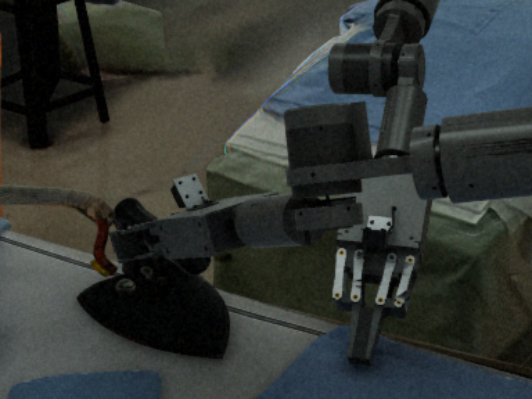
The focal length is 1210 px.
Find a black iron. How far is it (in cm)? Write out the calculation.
Location: (200, 317)
Opposite edges: (77, 300), (227, 309)
Apparent size = sqrt((227 - 77)^2 + (309 - 300)^2) = 150 px
True size ≈ 17.1 cm
Distance = focal length * true size / apparent size = 1210 * 17.1 / 150 = 137.9 cm
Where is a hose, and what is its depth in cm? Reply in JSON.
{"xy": [90, 205], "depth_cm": 139.3}
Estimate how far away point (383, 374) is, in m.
1.23
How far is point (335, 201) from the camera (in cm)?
100.1
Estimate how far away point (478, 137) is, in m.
0.95
